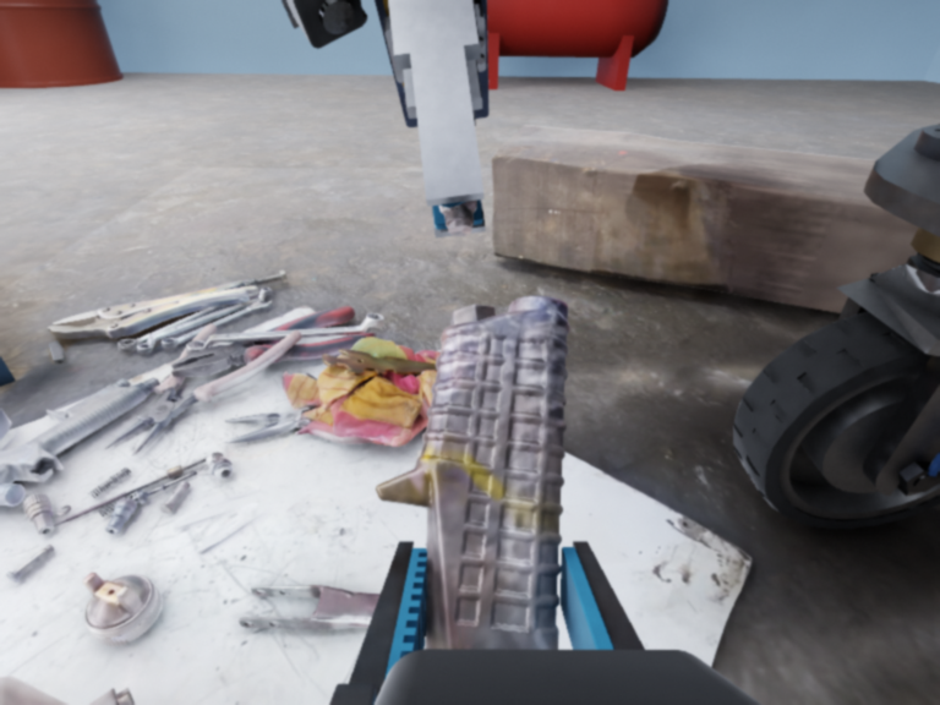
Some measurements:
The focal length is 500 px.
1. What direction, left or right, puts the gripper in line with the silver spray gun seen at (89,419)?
left
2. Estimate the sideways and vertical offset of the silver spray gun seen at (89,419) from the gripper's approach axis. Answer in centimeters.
left by 32.4 / down by 4.5
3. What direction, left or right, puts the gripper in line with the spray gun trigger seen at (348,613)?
left
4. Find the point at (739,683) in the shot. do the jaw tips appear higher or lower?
higher
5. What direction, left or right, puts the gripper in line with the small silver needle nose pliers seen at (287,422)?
left
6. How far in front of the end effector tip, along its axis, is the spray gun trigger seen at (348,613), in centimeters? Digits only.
15.6
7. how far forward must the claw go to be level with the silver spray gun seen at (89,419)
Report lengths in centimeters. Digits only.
29.3
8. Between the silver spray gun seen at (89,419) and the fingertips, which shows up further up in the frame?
the silver spray gun seen at (89,419)
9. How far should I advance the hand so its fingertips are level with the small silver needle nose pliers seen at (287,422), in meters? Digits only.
0.303
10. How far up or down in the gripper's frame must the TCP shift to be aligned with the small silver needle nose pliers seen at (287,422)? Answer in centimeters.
down by 5.1
